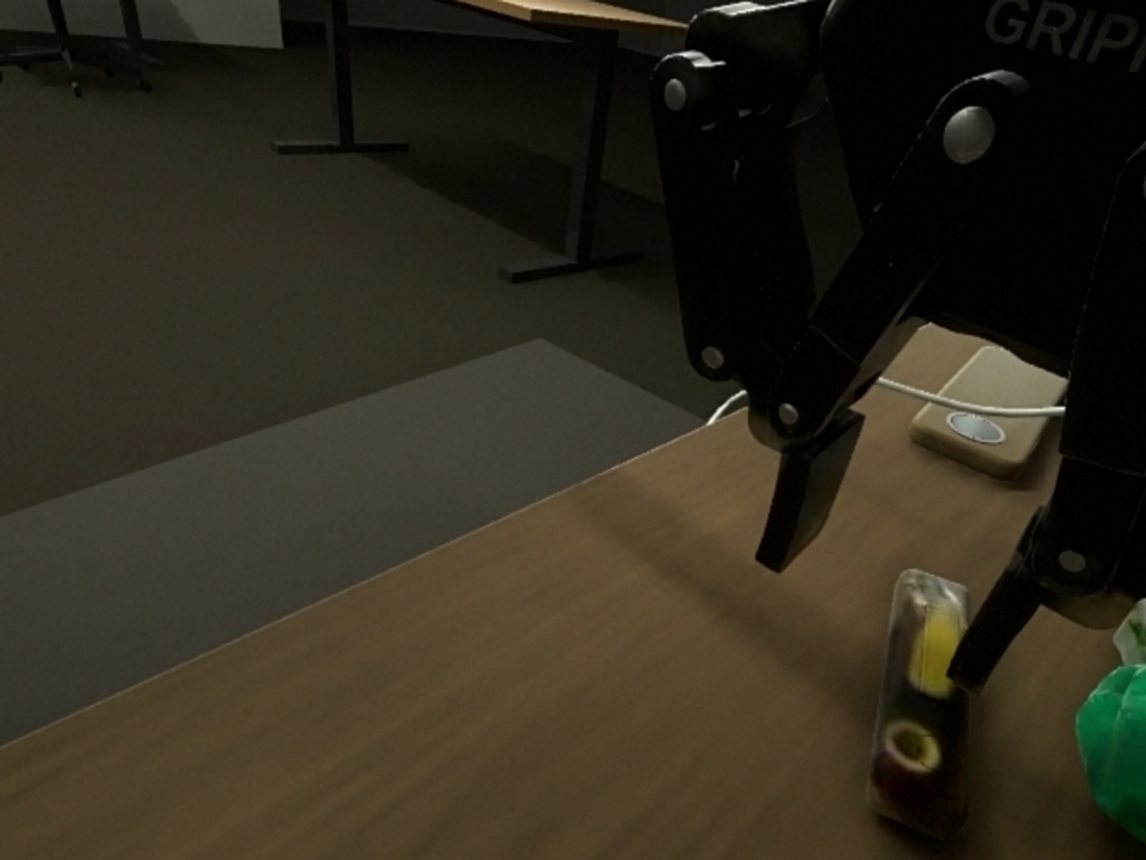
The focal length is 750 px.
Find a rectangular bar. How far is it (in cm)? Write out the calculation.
Position in the image: (929, 765)
Edges: (879, 704), (969, 704)
Size in pixels = 969 - 879 = 90 px
Real size ≈ 2.6 cm
Distance from the camera = focal length · real size / size in pixels = 750 · 2.6 / 90 = 21.7 cm
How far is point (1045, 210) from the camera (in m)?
0.102
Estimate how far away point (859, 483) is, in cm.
34.6
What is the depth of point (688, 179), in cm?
13.3
